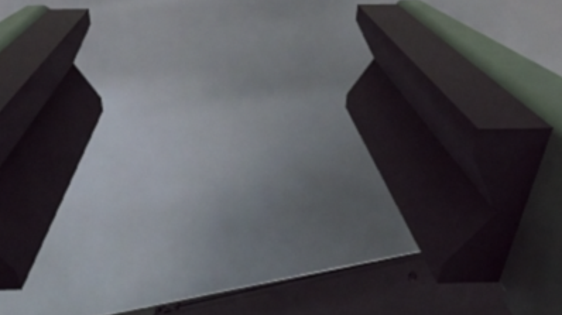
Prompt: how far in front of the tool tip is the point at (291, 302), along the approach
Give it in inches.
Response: 10.1

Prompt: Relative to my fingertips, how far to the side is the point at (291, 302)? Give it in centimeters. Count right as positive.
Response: 7.2

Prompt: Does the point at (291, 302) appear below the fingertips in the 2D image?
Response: yes

